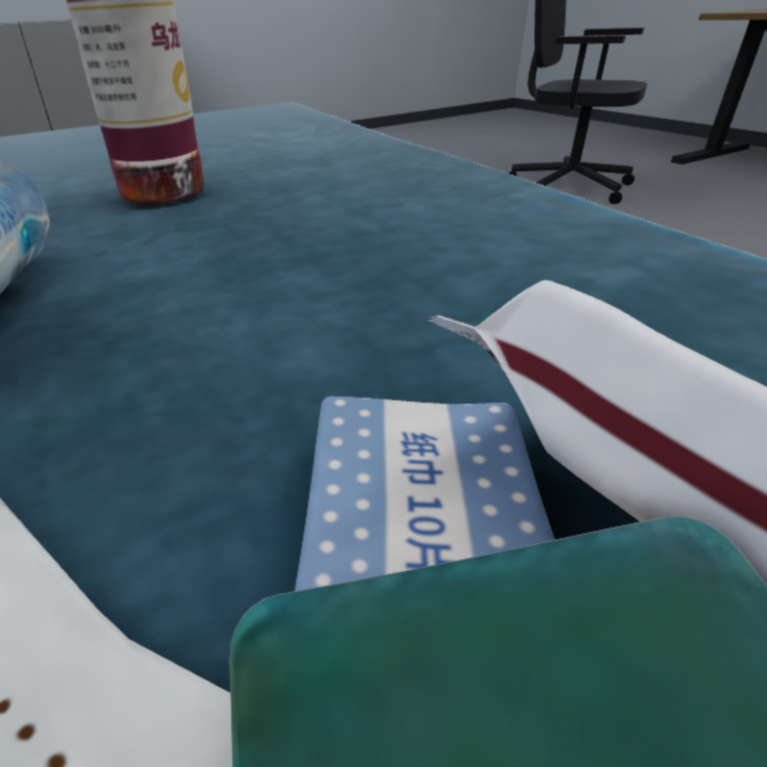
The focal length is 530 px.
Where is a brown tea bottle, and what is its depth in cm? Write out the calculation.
Location: (149, 113)
Edges: (94, 105), (189, 88)
Span in pixels = √((189 − 94)² + (105 − 88)²) = 97 px
Real span ≈ 6.3 cm
Depth = focal length × real span / span in pixels = 530 × 6.3 / 97 = 34.4 cm
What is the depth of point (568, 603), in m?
0.06
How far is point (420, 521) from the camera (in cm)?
11.3
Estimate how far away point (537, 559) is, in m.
0.07
